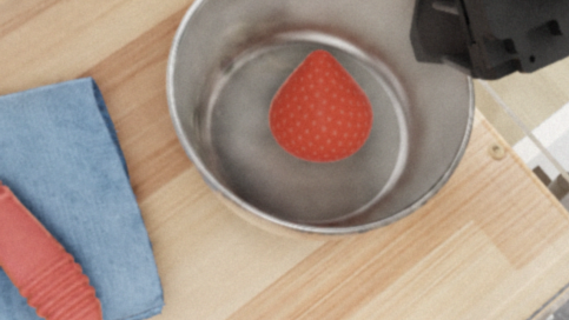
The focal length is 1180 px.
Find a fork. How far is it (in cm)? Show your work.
Position in the image: (73, 305)
Opposite edges: (17, 288), (63, 247)
Span in the image = sqrt((63 - 17)**2 + (288 - 247)**2) = 62 px
Real span ~ 2.3 cm
Depth = focal length * real span / span in the image = 1180 * 2.3 / 62 = 43.8 cm
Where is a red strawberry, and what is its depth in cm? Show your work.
Position in the image: (316, 132)
Opposite edges: (285, 80), (356, 151)
Span in the image = sqrt((356 - 285)**2 + (151 - 80)**2) = 100 px
Real span ~ 4.0 cm
Depth = focal length * real span / span in the image = 1180 * 4.0 / 100 = 47.2 cm
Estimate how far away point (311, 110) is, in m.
0.459
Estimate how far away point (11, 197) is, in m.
0.463
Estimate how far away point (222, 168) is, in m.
0.483
